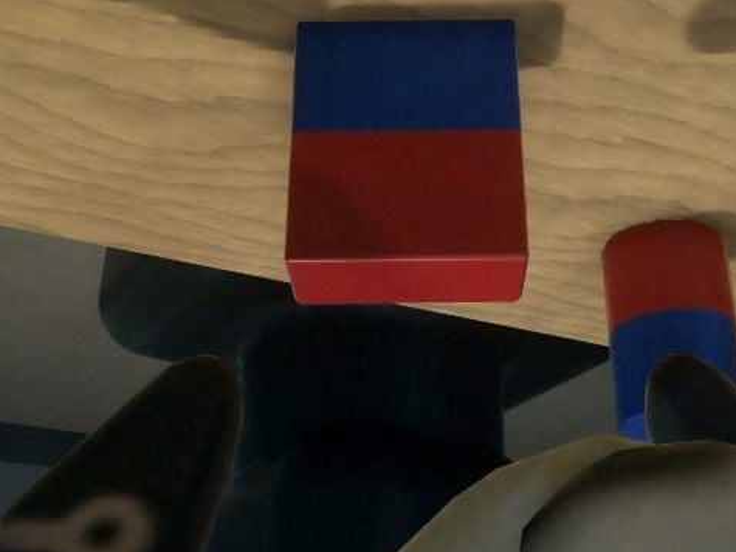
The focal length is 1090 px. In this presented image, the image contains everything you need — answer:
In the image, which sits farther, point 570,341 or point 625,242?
point 570,341

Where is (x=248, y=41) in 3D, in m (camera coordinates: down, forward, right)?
(-0.029, 0.132, -0.015)

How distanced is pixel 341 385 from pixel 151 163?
30.3 cm

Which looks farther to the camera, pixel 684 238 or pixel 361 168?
pixel 684 238

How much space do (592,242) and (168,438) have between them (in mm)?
98

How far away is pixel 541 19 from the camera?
12.7 cm

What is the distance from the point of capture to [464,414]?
462 millimetres

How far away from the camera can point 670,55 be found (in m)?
0.133

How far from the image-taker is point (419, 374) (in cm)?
45.9

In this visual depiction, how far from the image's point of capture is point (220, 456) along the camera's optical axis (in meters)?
0.106

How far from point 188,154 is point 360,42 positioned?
4.1 centimetres

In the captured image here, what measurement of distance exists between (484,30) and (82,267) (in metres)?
1.918

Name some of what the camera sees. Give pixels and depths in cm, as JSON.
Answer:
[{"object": "red-blue rectangular block", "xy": [453, 183], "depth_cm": 11.7}]

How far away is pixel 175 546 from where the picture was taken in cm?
9.8

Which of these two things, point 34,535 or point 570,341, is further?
point 570,341

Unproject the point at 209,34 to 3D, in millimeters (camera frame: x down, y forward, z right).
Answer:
(-29, 131, -19)

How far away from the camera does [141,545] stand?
0.095 meters

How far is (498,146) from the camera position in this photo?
11.9cm
